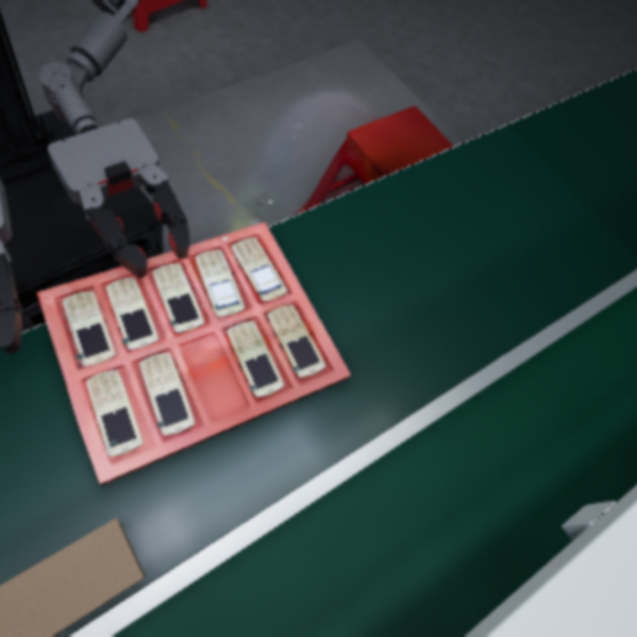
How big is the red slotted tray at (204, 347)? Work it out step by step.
True size ≈ 44.0 cm
Opposite edges: (67, 390), (302, 289)
Size in the image = √((302 - 67)² + (390 - 289)²) = 256 px
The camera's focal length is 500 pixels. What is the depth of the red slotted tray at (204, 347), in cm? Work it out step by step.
Distance = focal length × true size / size in the image = 500 × 44.0 / 256 = 85.9 cm
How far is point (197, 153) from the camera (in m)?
2.08
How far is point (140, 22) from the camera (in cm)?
232.8
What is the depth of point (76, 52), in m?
1.04
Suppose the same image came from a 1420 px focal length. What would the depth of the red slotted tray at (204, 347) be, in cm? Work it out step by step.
Distance = focal length × true size / size in the image = 1420 × 44.0 / 256 = 244.1 cm
